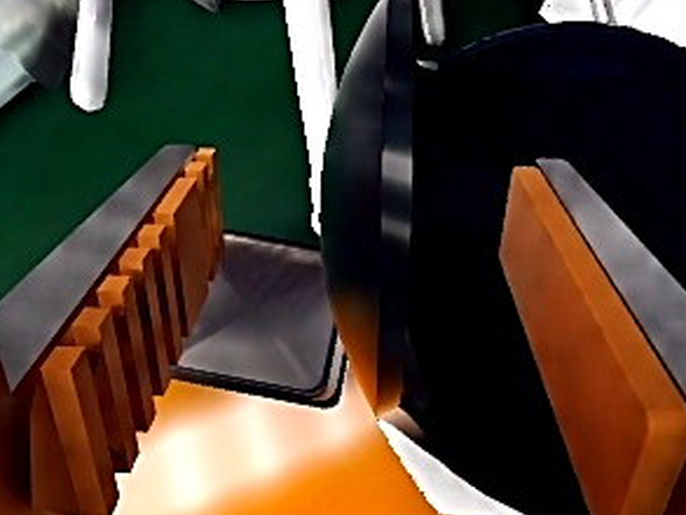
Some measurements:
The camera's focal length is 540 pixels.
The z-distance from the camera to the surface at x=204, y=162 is 6.4 centimeters.
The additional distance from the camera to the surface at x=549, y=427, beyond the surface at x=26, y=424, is 7.6 centimeters.
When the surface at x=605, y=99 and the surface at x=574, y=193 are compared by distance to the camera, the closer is the surface at x=574, y=193.
